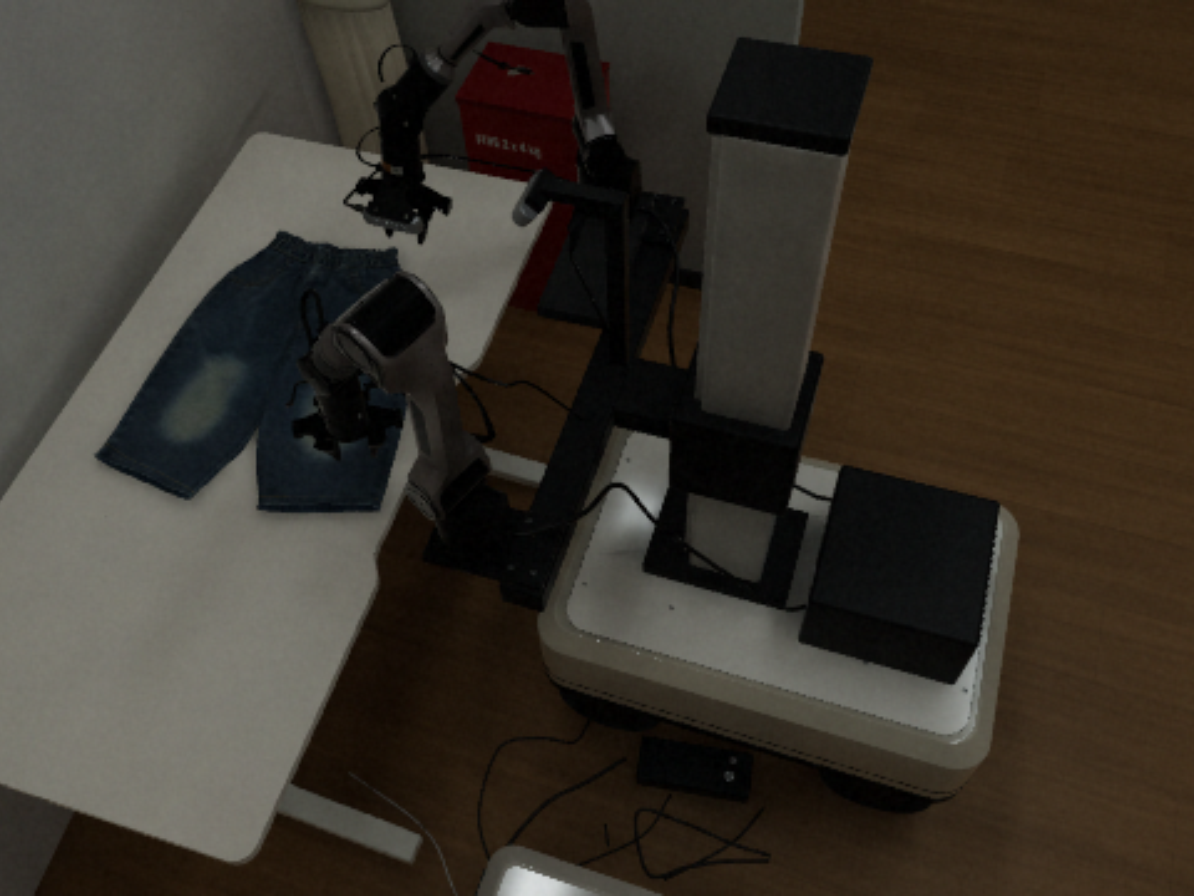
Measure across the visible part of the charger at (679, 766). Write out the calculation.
Real size: about 20.6 cm
Edge pixels: (639, 760), (750, 778)
Size in pixels = sqrt((750 - 639)^2 + (778 - 760)^2) = 112 px
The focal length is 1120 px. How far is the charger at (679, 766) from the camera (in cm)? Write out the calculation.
Distance = focal length * real size / size in pixels = 1120 * 20.6 / 112 = 206.0 cm
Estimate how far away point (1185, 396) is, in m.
2.501
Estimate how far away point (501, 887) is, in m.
1.634
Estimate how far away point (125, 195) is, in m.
1.896
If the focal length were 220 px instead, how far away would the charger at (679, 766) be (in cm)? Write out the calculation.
Distance = focal length * real size / size in pixels = 220 * 20.6 / 112 = 40.5 cm
